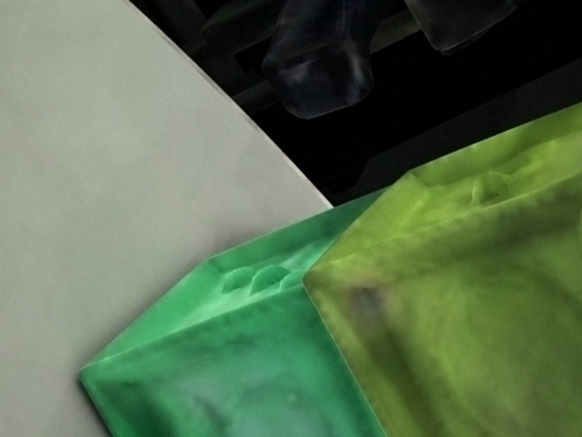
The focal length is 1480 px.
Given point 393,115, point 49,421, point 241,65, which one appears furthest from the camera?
point 241,65

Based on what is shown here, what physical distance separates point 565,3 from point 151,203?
0.449 meters

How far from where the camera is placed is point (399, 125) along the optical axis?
783mm

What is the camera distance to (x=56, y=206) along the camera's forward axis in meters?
0.287

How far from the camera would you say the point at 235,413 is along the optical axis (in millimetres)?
267

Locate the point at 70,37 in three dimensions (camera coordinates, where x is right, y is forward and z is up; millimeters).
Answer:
(-46, 311, 38)

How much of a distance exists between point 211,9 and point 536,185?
4.449 ft

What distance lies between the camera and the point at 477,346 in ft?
0.782

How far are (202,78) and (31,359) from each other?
0.328ft

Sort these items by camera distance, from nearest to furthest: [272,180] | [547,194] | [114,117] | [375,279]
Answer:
[547,194] → [375,279] → [114,117] → [272,180]

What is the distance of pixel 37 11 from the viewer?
12.01 inches

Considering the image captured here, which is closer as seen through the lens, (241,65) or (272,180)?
(272,180)

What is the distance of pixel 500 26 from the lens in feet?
2.410

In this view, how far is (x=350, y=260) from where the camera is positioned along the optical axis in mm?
240

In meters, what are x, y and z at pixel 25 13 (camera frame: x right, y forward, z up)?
(-0.054, 0.302, 0.042)

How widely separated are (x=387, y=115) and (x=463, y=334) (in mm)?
549

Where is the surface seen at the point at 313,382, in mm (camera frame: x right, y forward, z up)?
(4, 258, -28)

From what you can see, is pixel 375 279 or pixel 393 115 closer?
pixel 375 279

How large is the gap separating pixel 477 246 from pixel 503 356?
0.061 ft

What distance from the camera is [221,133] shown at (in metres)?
0.342

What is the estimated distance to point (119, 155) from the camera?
0.309 meters

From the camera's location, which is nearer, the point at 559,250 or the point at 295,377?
the point at 559,250
